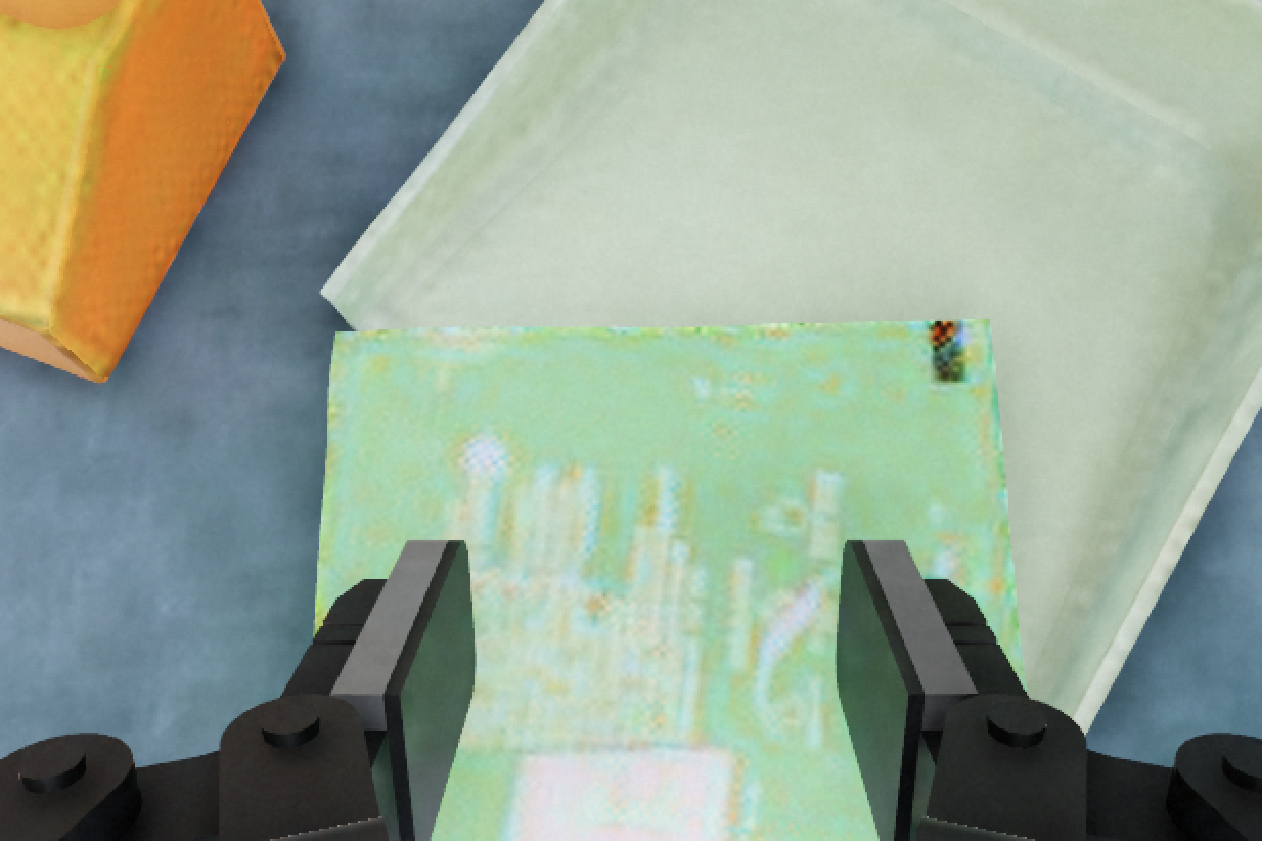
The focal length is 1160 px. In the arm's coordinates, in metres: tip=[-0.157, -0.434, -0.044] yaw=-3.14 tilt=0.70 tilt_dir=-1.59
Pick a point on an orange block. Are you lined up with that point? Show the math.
Orange block: at (48, 170)
Spot straight below the gripper: (653, 640)
Offset right in the image ≈ -0.081 m
Offset up in the image ≈ 0.059 m
Image right, in the arm's axes = (cos(yaw), sin(yaw)) = (cos(-3.14), sin(-3.14)) = (-1.000, -0.002)
Image up, in the arm's axes = (-sin(yaw), cos(yaw)) = (0.002, -1.000)
Move = offset right × image right + offset up × image up = -0.081 × (-1.000, -0.002) + 0.059 × (0.002, -1.000) = (0.081, -0.059) m
Goal = tip + move = (-0.157, -0.434) + (0.081, -0.059) = (-0.076, -0.493) m
Length of the move = √(0.081² + (-0.059)²) = 0.100 m
Lined up (within 0.02 m)? 0.100 ≥ 0.02, so no
